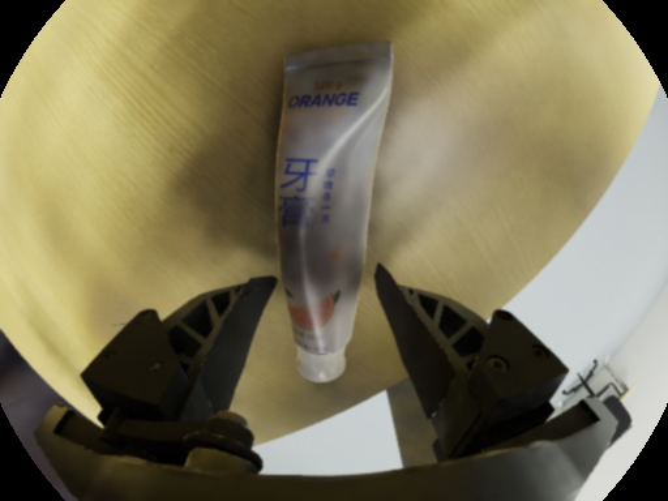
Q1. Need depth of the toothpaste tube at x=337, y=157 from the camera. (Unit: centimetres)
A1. Its depth is about 9.1 centimetres.

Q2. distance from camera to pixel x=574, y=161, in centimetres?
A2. Maybe 11.5 centimetres.

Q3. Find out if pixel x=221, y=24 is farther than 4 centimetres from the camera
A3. Yes

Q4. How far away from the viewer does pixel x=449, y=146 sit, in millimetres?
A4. Its depth is about 115 millimetres.

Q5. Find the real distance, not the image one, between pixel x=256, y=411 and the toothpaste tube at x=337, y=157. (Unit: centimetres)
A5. About 24.2 centimetres, straight-line.

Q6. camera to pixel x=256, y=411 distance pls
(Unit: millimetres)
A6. Somewhere near 209 millimetres.

